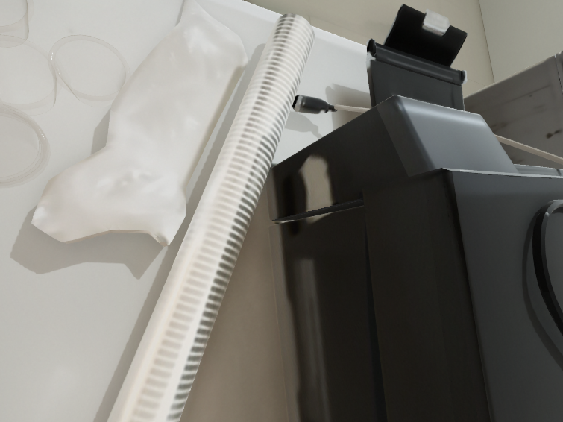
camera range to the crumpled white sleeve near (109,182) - 19 centimetres
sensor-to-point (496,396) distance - 11 centimetres
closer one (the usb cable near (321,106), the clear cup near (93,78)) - The clear cup
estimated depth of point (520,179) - 15 centimetres
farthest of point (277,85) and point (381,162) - Point (277,85)
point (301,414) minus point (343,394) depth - 5 centimetres
